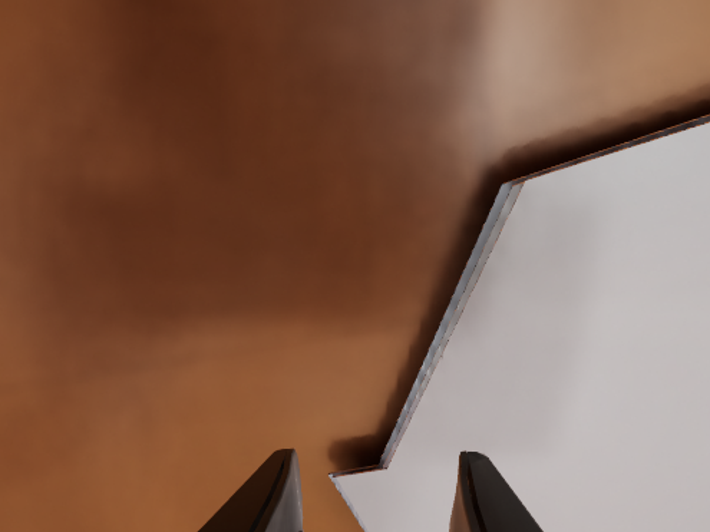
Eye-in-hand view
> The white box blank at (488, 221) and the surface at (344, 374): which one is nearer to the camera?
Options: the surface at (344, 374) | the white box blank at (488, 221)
the white box blank at (488, 221)
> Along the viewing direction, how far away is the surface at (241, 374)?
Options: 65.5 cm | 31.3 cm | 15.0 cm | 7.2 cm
15.0 cm
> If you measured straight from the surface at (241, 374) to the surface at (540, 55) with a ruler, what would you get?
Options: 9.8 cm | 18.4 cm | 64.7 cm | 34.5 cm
9.8 cm
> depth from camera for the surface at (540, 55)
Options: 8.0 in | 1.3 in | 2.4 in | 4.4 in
4.4 in
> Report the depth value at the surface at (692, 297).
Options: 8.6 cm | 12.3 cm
12.3 cm
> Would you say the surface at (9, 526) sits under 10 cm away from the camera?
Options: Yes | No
No
